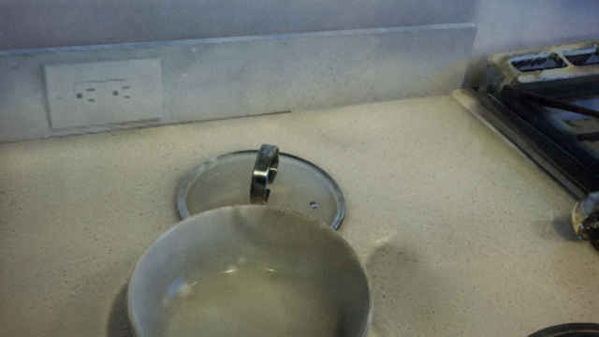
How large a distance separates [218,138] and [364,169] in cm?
17.9

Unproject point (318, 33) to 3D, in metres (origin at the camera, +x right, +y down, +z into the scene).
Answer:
(0.024, -0.170, 0.736)

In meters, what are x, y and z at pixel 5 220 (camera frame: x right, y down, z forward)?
(-0.279, 0.049, 0.555)

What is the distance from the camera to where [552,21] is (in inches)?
34.81

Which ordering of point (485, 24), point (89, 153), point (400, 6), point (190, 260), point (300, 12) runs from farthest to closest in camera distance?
point (485, 24)
point (400, 6)
point (300, 12)
point (89, 153)
point (190, 260)

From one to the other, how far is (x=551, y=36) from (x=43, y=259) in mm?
777

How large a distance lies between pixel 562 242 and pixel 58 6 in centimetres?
58.1

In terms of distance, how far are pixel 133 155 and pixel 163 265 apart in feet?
0.742

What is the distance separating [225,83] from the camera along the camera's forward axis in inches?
28.09

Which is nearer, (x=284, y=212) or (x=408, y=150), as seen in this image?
(x=284, y=212)

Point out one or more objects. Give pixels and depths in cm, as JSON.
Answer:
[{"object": "black stove grate", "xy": [525, 104], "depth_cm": 75.6}]

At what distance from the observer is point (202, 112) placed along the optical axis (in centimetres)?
72.5

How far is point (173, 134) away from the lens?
0.704m

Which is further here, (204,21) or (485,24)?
(485,24)

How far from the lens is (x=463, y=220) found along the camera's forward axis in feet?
2.042

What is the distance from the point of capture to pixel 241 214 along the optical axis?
0.500 meters

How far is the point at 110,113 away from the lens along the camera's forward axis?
0.681m

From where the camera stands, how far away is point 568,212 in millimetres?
653
